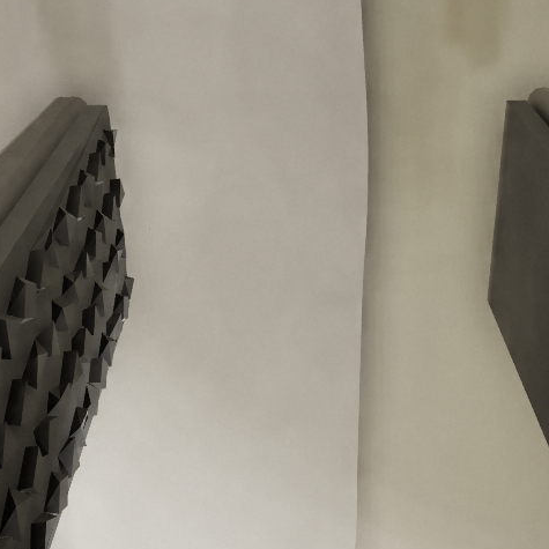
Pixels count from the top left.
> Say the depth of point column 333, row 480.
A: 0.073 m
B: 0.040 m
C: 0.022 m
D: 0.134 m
D
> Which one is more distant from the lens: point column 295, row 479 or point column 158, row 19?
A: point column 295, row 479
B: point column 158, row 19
A
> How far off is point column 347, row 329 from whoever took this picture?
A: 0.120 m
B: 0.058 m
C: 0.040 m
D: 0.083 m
A
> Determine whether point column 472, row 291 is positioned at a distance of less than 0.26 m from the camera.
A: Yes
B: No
A
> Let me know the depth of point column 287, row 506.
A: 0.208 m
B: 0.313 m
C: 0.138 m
C
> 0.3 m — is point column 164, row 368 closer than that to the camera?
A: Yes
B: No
A
